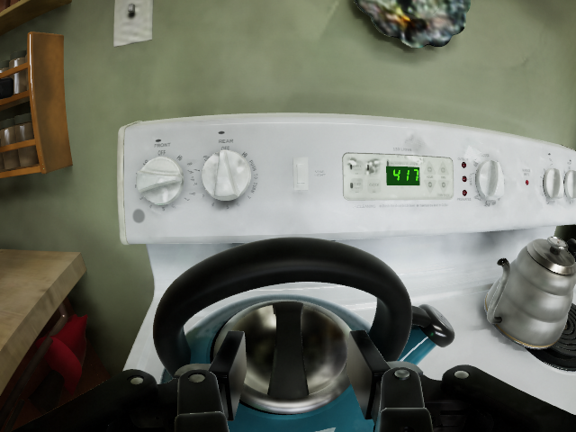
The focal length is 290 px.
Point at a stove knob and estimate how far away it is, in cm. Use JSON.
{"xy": [217, 176], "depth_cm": 27.2}
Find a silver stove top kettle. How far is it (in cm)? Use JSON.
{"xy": [528, 314], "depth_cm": 25.3}
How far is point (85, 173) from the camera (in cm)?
42.3
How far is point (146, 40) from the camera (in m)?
0.349
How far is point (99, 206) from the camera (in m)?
0.451
